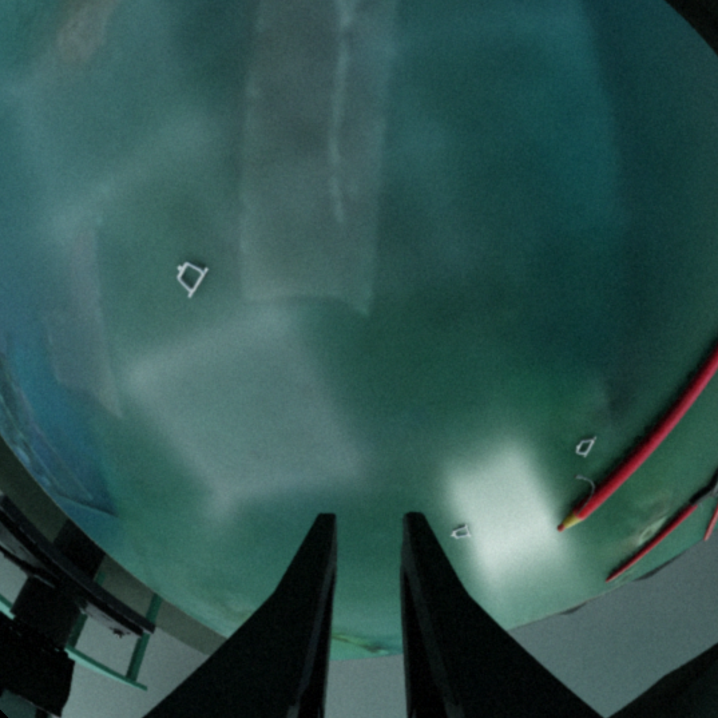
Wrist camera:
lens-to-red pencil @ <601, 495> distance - 14.7 centimeters.
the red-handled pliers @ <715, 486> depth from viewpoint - 15.8 centimeters.
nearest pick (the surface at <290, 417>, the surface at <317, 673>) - The surface at <317, 673>.
